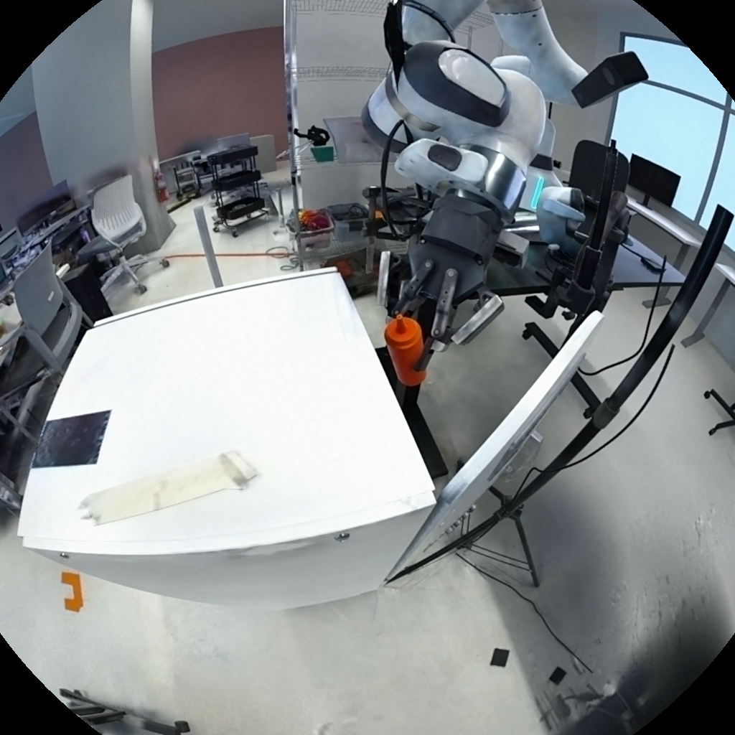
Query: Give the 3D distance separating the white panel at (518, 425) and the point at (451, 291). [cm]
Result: 16.6
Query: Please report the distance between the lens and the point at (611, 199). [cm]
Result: 28.3
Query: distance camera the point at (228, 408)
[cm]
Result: 19.1
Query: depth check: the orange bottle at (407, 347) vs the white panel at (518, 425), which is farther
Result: orange bottle
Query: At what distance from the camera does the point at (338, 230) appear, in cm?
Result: 182.5
